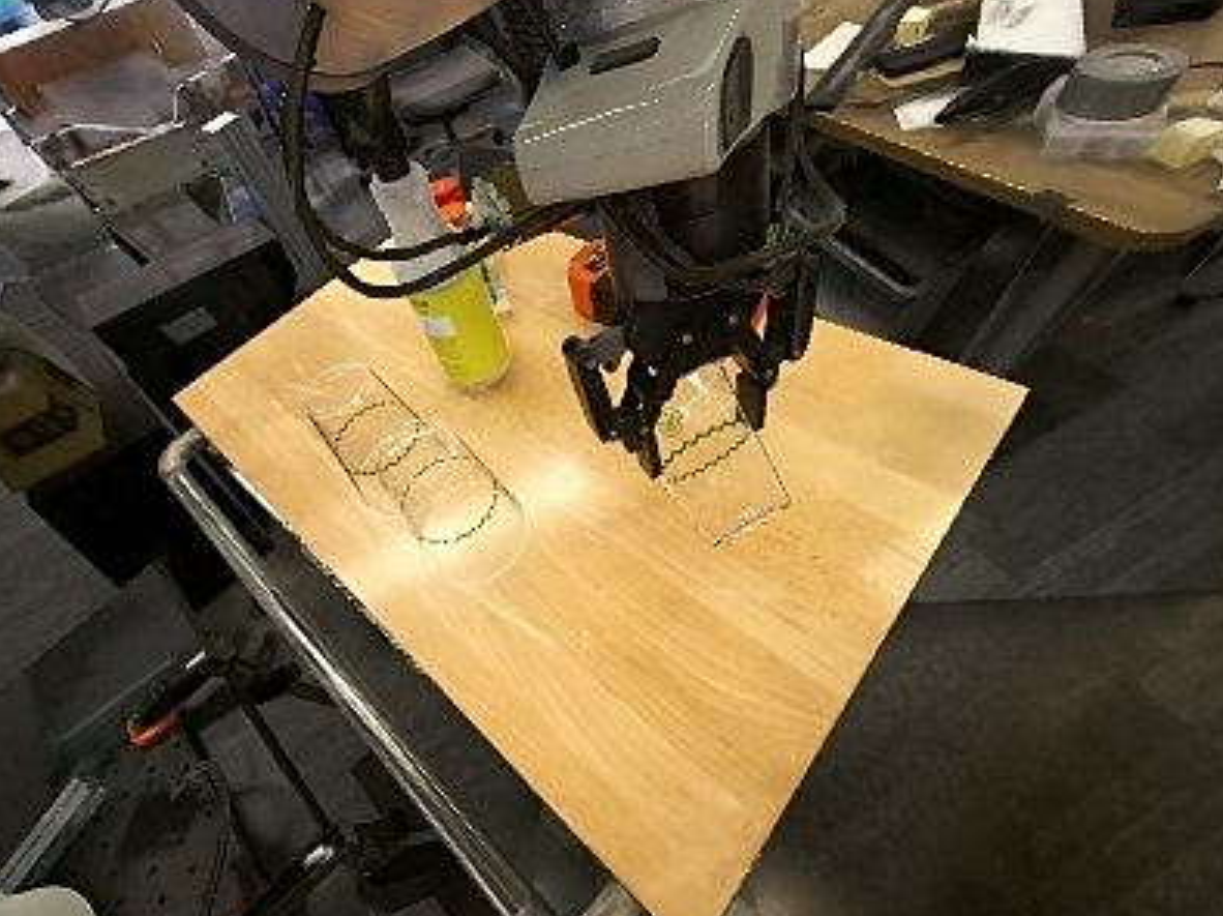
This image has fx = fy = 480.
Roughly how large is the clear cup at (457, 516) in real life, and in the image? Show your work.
True size ≈ 13.0 cm
Edges: (382, 441), (509, 568)
Apparent size = √((509 − 382)² + (568 − 441)²) = 180 px
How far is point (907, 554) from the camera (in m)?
0.323
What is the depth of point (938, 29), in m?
1.045
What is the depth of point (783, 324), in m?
0.277
